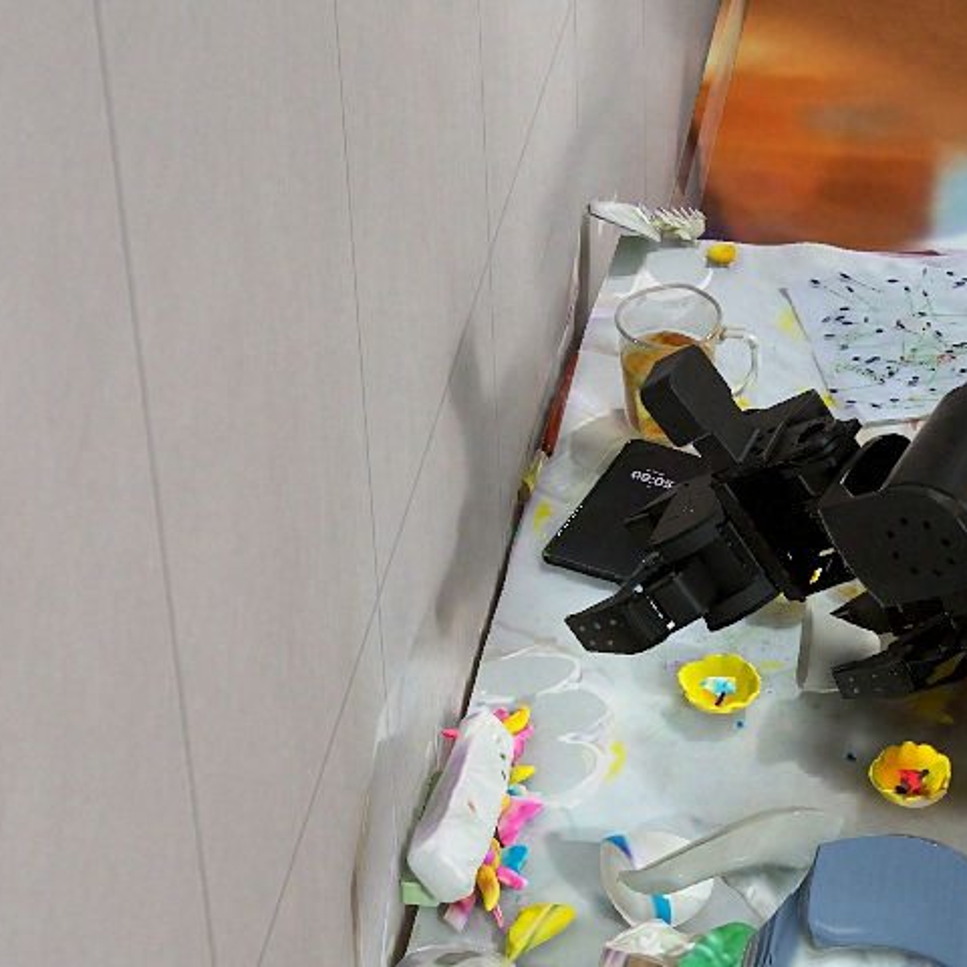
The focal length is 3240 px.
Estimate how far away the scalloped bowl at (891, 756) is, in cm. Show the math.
Physical size ≈ 5.6 cm
Edge pixels: (870, 765), (948, 783)
Size in the image = √((948 - 870)² + (783 - 765)²) = 80 px
Distance from the camera = focal length · physical size / size in the image = 3240 · 5.6 / 80 = 226.8 cm
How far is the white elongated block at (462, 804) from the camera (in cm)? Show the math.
Physical size ≈ 5.0 cm
Edge pixels: (431, 793), (497, 818)
Size in the image = √((497 - 431)² + (818 - 793)²) = 71 px
Distance from the camera = focal length · physical size / size in the image = 3240 · 5.0 / 71 = 228.2 cm
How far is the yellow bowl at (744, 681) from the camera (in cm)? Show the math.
Physical size ≈ 6.0 cm
Edge pixels: (678, 683), (761, 683)
Size in the image = 761 - 678 = 83 px
Distance from the camera = focal length · physical size / size in the image = 3240 · 6.0 / 83 = 234.2 cm
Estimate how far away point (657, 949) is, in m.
2.102
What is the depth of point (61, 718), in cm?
136.8
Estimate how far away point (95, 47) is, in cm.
134.3
